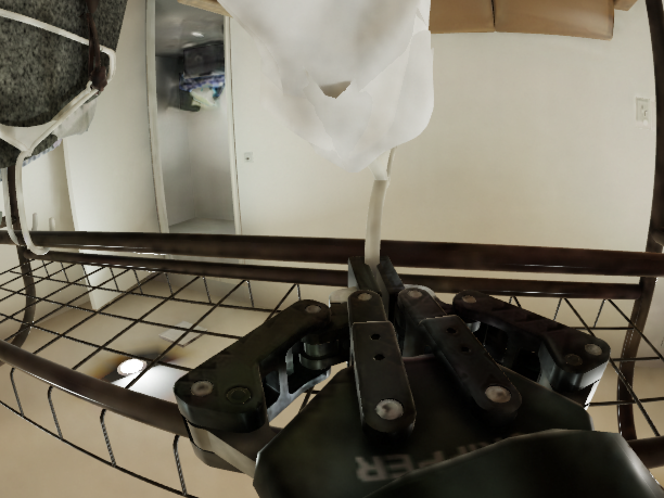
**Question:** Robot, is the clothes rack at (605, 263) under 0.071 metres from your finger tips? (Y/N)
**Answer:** N

